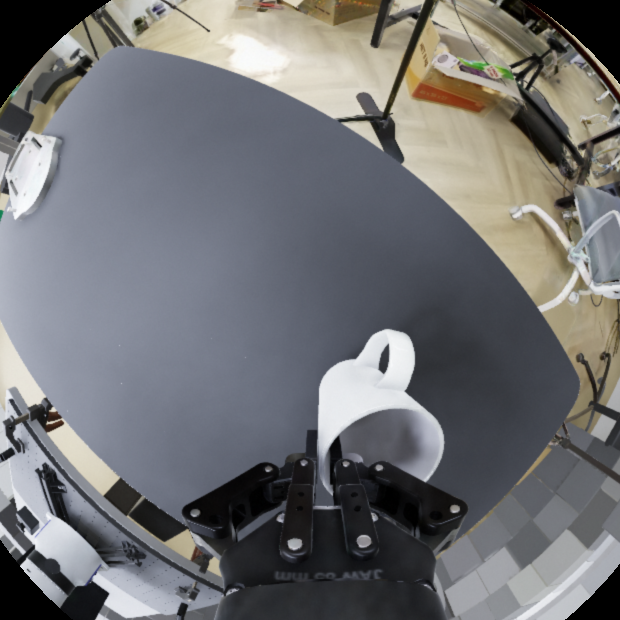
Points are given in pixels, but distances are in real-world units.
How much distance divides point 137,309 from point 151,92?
37.0 cm

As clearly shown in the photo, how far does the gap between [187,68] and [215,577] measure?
96.0cm

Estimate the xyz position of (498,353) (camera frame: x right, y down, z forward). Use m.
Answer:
(0.270, 0.059, 0.310)

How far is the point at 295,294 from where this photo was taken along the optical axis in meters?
0.308

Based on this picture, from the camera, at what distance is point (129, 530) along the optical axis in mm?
300

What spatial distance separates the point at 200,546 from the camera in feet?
0.257

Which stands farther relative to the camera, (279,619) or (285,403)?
(285,403)

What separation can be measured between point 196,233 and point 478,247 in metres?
0.367

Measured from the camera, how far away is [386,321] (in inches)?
12.15

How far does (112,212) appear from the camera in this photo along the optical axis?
0.302 metres

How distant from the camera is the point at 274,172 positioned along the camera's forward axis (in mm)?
297

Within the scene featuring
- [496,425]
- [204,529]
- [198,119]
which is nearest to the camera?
[204,529]

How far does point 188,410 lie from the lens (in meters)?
0.321

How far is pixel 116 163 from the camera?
29.6 centimetres

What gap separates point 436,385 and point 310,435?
228 millimetres

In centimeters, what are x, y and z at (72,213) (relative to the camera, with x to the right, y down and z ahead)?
(-40.2, -16.9, 30.2)

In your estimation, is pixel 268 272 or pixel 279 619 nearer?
pixel 279 619

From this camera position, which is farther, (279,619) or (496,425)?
(496,425)

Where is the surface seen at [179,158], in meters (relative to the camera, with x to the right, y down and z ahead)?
(-0.181, -0.211, 0.296)

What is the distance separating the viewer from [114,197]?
0.985 feet

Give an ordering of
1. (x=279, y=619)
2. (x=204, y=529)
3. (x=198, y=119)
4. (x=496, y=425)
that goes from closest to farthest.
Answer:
(x=279, y=619)
(x=204, y=529)
(x=198, y=119)
(x=496, y=425)

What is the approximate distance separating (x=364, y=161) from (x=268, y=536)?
0.362 meters

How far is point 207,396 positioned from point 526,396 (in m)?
0.490
